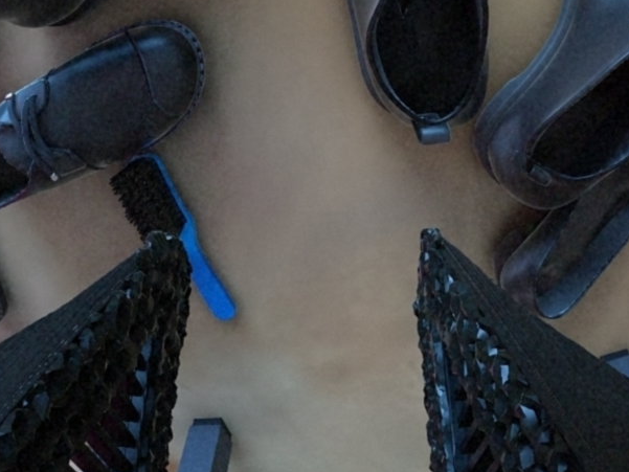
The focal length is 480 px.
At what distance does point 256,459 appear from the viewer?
608 millimetres

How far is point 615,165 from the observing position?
0.846 ft

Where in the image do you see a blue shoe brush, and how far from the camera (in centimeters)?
(151, 185), 36.4 centimeters

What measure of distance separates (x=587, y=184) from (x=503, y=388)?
27.8cm

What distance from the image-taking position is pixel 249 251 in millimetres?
430

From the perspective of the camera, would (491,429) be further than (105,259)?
No

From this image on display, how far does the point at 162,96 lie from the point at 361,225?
19.6cm

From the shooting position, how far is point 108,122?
31.3 centimetres

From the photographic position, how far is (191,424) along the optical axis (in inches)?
22.57

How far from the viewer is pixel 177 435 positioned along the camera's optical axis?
590 millimetres

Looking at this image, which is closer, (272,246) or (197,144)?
(197,144)

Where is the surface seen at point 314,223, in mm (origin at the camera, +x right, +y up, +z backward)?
(0, 11, -412)

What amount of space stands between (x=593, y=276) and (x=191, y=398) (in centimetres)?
45.3

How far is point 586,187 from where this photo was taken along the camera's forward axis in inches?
11.15

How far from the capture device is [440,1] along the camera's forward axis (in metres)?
0.287

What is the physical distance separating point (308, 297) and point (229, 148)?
0.530 feet

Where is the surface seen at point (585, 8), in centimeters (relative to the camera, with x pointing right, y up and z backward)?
(18.7, 15.4, -26.9)

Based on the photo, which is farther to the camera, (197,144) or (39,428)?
(197,144)
